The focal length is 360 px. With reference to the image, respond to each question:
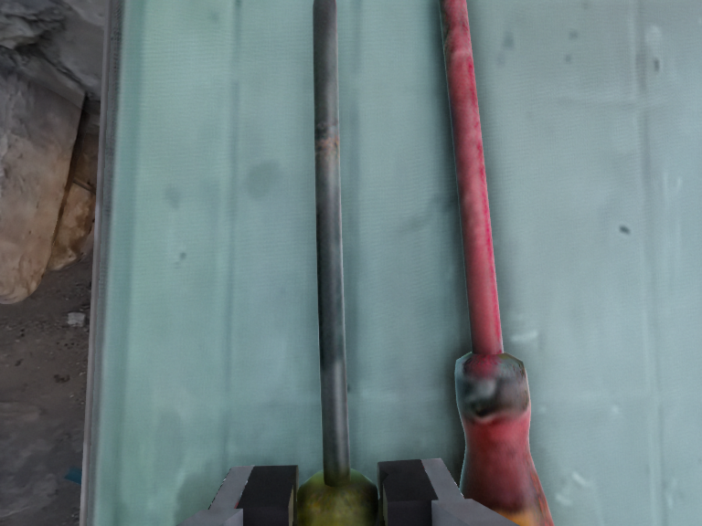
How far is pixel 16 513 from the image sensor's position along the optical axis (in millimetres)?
681

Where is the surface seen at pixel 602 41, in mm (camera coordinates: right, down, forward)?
(88, -77, 125)

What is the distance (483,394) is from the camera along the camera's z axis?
0.094 meters

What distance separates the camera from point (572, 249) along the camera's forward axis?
11.9 cm

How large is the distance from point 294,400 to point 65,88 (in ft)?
2.455

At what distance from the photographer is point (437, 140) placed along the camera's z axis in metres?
0.117

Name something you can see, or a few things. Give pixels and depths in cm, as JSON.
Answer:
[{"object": "yellow screwdriver", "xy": [341, 494], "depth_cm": 7.2}]

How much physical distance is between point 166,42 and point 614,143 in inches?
5.92

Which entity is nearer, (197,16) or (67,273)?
(197,16)

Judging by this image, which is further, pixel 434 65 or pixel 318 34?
pixel 434 65

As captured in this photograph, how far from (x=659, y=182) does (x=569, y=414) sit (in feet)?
0.279

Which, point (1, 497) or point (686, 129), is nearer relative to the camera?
point (686, 129)

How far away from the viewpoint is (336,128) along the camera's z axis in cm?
8.2

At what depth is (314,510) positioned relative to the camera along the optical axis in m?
0.070

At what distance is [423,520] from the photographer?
0.216 feet

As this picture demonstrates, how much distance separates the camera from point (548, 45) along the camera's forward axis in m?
0.123

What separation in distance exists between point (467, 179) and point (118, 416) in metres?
0.122

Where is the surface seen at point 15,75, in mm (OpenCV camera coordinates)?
(-512, -286, 547)
